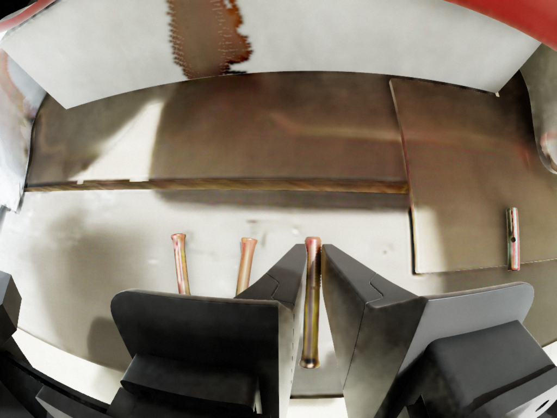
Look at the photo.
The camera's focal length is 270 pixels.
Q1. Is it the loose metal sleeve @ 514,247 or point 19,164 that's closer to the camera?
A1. loose metal sleeve @ 514,247

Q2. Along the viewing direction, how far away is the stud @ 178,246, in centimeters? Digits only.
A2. 13.9

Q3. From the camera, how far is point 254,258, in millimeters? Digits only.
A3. 144

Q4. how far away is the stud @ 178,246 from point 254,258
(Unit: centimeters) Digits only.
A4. 4.3

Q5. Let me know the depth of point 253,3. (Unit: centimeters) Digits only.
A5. 11.8

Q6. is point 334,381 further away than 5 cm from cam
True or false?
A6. true

